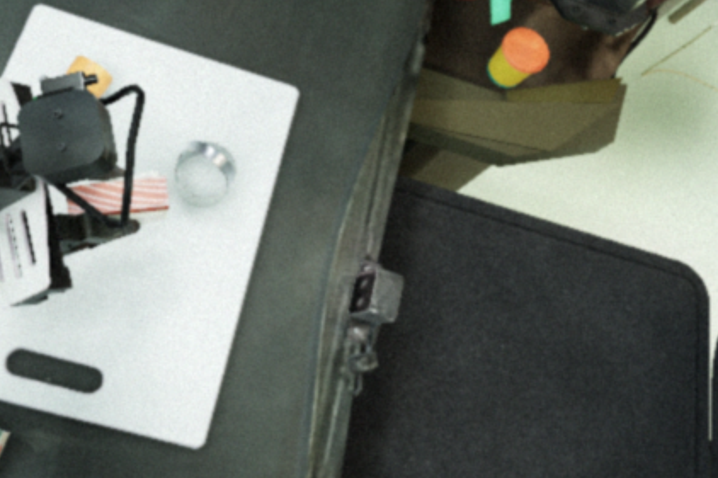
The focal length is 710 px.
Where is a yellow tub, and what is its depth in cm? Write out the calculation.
Pixel: (502, 68)
Edge pixels: (488, 74), (542, 39)
Span in the image = √((542 − 488)² + (74 − 39)²) = 64 px
Physical span ≈ 8.6 cm
Distance from the camera = focal length × physical span ÷ span in the image = 710 × 8.6 ÷ 64 = 95.4 cm
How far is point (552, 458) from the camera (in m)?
0.826
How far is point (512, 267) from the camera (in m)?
0.899
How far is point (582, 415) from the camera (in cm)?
85.3
